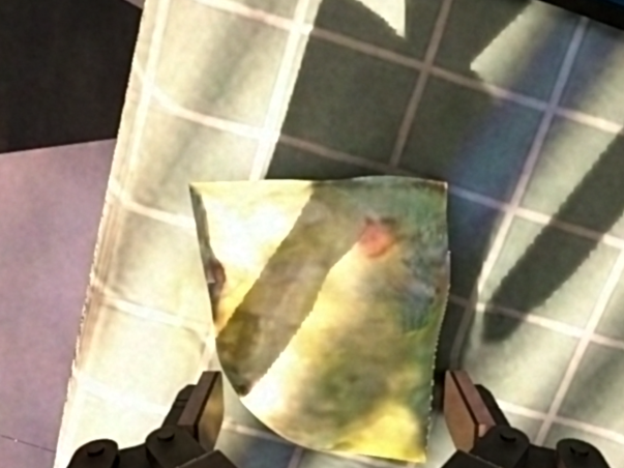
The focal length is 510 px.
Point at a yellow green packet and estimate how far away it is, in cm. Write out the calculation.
Location: (324, 268)
Opposite edges: (213, 326), (442, 317)
Apparent size = √((442 − 213)² + (326 − 317)²) = 229 px
Physical size ≈ 8.2 cm
Depth = focal length × physical size ÷ apparent size = 510 × 8.2 ÷ 229 = 18.3 cm
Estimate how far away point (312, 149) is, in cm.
18.3
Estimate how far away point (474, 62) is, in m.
0.178
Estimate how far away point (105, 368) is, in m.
0.203
